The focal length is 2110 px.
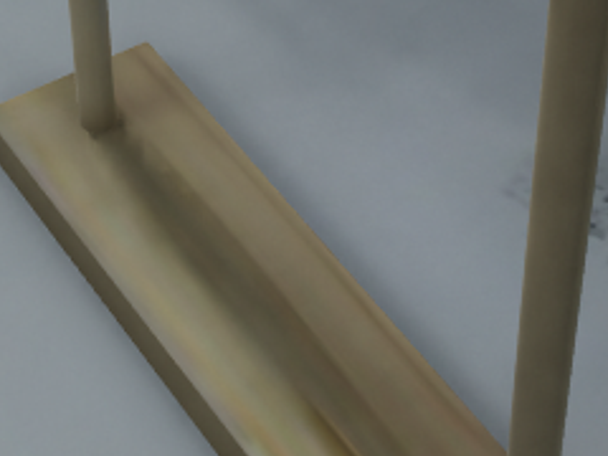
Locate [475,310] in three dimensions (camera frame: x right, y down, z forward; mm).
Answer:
(65, 32, 811)

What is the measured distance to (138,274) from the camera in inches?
31.29

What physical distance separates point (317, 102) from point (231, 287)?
4.74 inches

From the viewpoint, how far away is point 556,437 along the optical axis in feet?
1.999

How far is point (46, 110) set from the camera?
33.48 inches

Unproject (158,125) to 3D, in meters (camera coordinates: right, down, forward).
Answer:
(-0.059, -0.041, 0.847)

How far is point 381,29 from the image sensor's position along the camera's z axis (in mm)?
910

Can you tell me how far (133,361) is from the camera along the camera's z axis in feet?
2.597

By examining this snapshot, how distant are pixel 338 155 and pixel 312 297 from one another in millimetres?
91

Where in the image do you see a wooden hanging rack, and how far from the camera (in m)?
(125, 135), 0.842 m

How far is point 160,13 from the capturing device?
0.914 metres

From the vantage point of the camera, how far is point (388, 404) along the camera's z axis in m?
0.759

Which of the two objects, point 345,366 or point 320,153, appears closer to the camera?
point 345,366

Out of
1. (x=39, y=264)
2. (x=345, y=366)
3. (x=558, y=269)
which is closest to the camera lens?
(x=558, y=269)

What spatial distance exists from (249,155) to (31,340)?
12.6 cm

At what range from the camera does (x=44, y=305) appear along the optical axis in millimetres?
808

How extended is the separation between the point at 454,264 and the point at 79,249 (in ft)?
0.479

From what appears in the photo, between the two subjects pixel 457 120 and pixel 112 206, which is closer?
pixel 112 206
